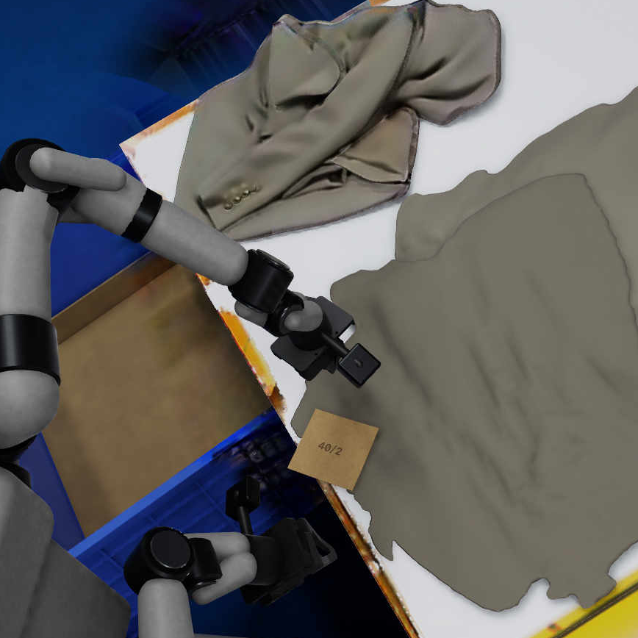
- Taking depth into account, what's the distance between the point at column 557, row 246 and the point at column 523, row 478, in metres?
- Approximately 0.33 m
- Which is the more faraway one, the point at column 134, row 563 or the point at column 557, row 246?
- The point at column 557, row 246
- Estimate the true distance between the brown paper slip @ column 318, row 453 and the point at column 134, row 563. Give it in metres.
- Approximately 0.41 m
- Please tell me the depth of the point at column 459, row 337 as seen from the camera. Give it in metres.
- Approximately 1.59 m
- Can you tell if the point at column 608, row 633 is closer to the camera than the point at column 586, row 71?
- Yes
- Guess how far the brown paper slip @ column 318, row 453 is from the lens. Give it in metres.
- Approximately 1.61 m
